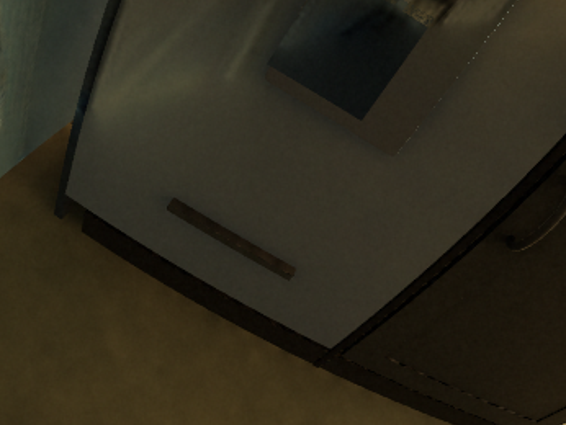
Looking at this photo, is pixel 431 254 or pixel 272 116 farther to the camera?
pixel 431 254

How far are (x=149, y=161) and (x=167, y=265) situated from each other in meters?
0.14

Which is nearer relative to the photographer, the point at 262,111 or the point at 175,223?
the point at 262,111

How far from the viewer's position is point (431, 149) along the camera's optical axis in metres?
0.32

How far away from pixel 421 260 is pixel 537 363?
0.21 m

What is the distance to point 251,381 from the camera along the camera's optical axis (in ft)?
1.61

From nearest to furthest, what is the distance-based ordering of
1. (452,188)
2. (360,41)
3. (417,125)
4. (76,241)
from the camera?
(360,41), (417,125), (452,188), (76,241)

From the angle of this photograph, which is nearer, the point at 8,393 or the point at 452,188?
the point at 452,188

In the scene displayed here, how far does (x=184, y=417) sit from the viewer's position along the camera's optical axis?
1.413ft

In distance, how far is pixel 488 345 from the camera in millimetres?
435

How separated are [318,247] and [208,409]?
0.701 ft

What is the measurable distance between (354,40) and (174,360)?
1.223 ft

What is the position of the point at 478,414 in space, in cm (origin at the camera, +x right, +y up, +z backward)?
(25.3, -27.2, -52.2)

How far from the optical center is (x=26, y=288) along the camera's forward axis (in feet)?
1.43

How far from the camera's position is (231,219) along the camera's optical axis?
41.9 centimetres

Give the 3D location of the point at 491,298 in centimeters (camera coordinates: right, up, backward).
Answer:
(19.5, -8.4, -39.1)

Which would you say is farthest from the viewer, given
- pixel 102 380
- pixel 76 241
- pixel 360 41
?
pixel 76 241

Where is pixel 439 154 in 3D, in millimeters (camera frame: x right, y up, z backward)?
(115, 42, -317)

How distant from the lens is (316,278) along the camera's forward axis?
0.44 meters

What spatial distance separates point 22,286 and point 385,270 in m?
0.38

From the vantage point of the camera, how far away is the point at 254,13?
290 mm

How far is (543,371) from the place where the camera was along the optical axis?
1.449 feet

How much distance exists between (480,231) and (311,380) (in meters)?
0.29
